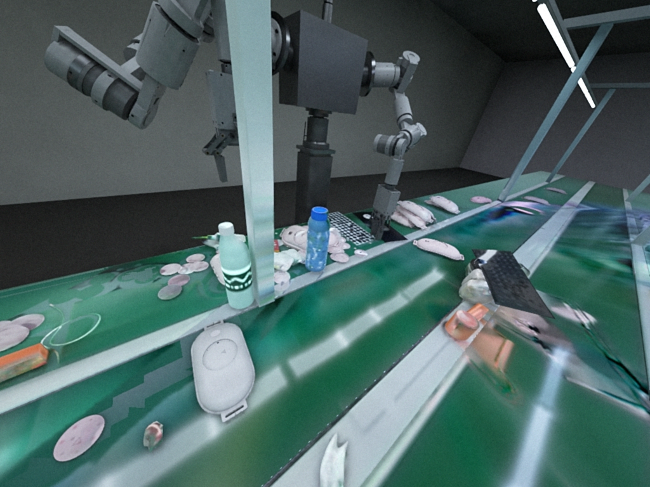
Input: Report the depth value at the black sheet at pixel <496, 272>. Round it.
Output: 65 centimeters
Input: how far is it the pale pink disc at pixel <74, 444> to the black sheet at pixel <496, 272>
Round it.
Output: 99 centimeters
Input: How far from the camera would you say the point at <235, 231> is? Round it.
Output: 221 centimeters
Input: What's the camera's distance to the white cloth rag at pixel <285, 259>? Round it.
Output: 64 centimeters
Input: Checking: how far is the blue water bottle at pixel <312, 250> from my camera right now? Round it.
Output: 61 centimeters
